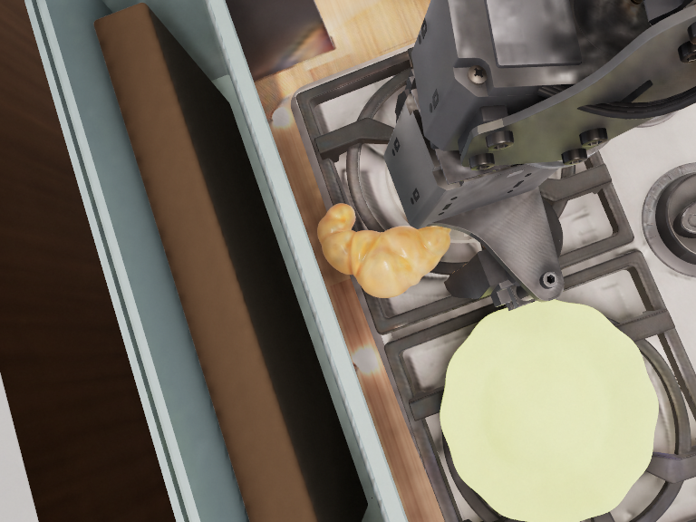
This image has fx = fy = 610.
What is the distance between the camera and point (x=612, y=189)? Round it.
29cm
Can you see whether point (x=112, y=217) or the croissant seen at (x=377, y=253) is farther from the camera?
the croissant seen at (x=377, y=253)
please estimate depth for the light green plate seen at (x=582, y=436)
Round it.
27cm
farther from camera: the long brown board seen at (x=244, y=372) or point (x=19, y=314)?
point (x=19, y=314)
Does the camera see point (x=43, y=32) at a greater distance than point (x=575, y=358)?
no
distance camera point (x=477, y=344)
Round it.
28cm
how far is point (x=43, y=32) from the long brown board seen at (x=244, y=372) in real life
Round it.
12cm
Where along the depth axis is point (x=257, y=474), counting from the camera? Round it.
19cm
